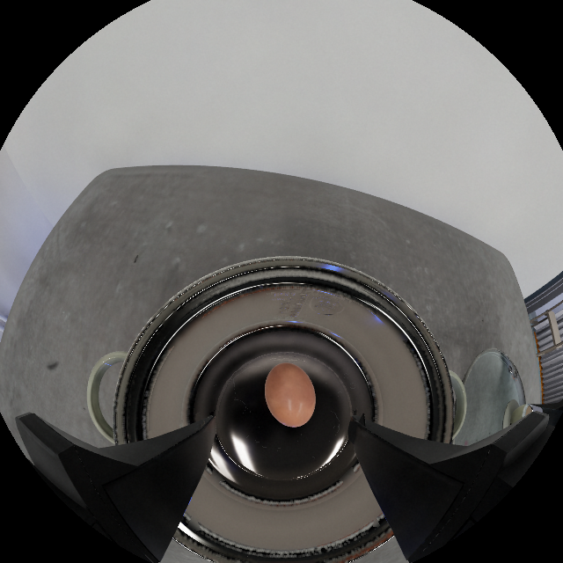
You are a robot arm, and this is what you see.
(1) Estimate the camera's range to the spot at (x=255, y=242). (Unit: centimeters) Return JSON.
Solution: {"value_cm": 32.6}
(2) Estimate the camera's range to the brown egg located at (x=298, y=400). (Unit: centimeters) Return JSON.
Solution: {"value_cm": 14.5}
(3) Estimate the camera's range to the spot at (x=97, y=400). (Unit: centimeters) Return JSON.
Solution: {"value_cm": 9.6}
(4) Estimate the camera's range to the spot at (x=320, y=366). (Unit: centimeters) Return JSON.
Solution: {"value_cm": 20.0}
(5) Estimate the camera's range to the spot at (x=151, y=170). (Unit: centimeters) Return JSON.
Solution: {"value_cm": 40.7}
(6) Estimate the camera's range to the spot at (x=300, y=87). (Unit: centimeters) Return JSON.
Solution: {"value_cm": 26.3}
